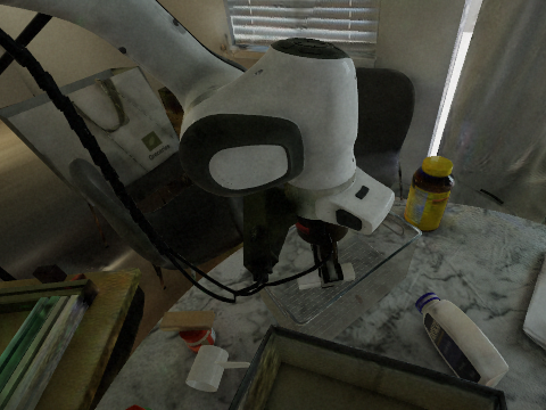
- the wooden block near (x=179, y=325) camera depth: 17.7 inches.
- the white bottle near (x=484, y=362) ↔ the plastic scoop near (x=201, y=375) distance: 14.8 inches.
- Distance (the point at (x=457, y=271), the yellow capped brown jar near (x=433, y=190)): 6.4 inches.
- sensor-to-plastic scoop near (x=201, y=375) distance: 16.2 inches.
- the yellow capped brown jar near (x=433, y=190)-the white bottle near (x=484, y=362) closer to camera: The white bottle.
